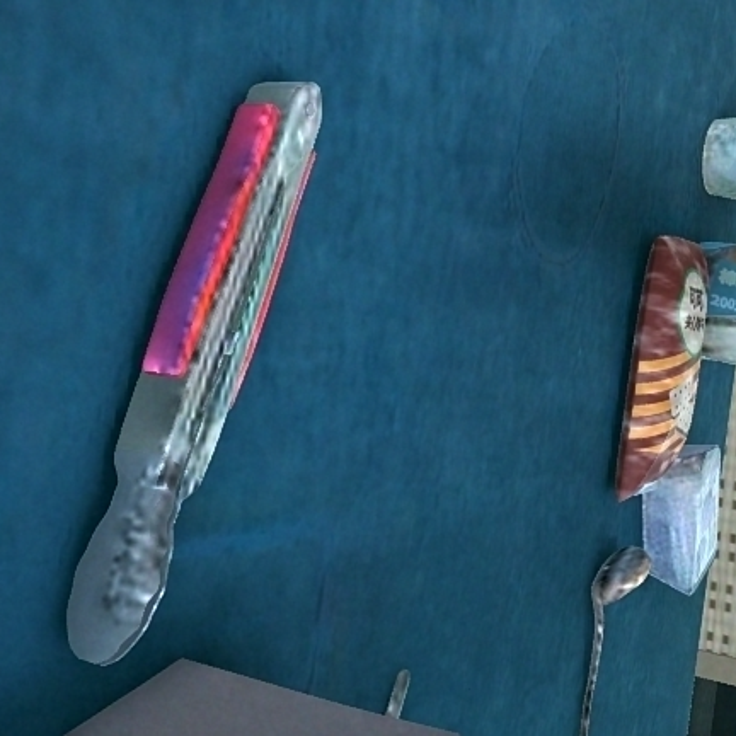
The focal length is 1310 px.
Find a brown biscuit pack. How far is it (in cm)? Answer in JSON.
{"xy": [643, 426], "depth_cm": 82.1}
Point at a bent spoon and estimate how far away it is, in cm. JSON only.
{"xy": [610, 586], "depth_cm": 82.1}
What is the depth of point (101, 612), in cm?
40.6
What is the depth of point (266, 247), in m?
0.45
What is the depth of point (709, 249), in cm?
88.9
